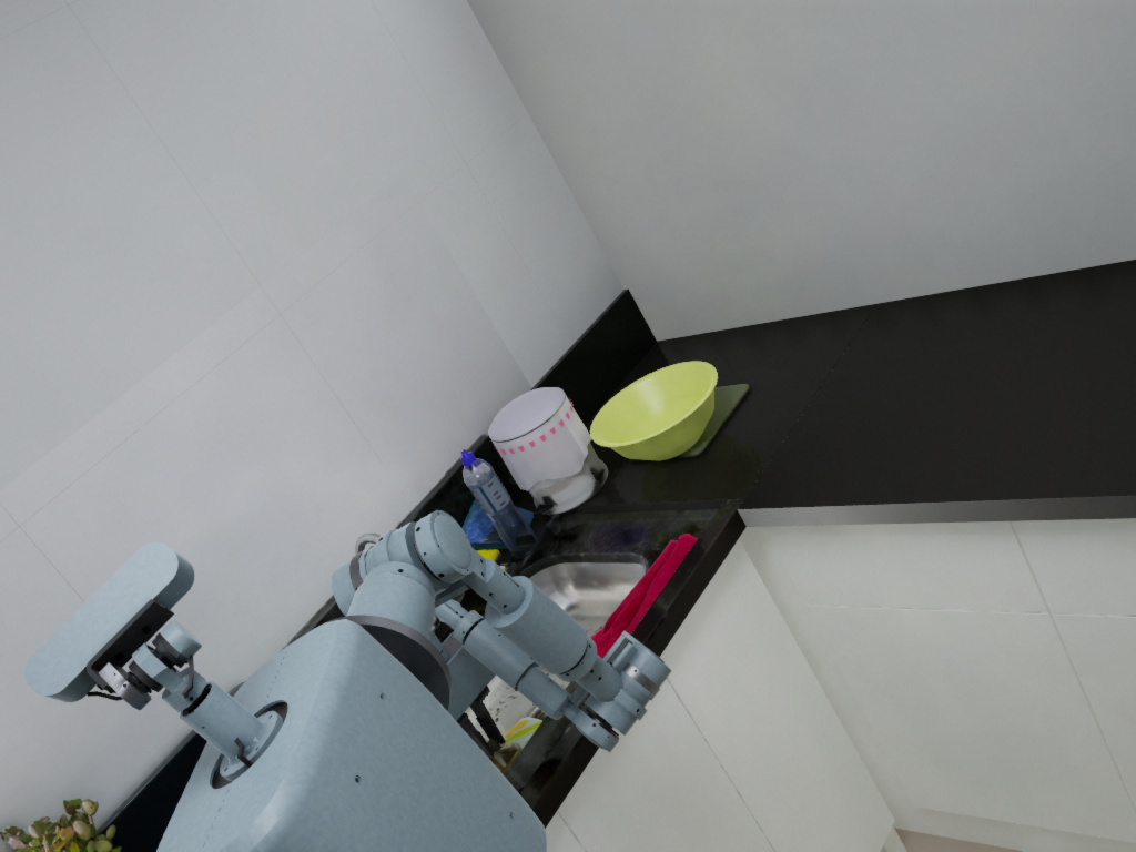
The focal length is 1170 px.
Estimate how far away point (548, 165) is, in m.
2.636
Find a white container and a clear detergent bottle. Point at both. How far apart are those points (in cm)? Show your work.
White container: at (545, 430), depth ≈ 225.4 cm
Clear detergent bottle: at (510, 517), depth ≈ 227.2 cm
Difference across the image ≈ 18.1 cm
Depth difference = 227.2 - 225.4 = 1.8 cm
Total distance = sqrt(difference across the image^2 + depth difference^2) = sqrt(18.1^2 + 1.8^2) = 18.2 cm
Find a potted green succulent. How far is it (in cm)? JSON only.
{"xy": [60, 837], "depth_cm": 168.3}
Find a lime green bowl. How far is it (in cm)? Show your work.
Location: (683, 412)
Opposite edges: (600, 445), (714, 389)
Apparent span = sqrt((714 - 600)^2 + (445 - 389)^2) = 127 px
Real span ≈ 24.1 cm
Depth = focal length * real span / apparent span = 1170 * 24.1 / 127 = 222.0 cm
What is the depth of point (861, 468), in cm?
193.3
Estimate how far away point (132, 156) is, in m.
1.944
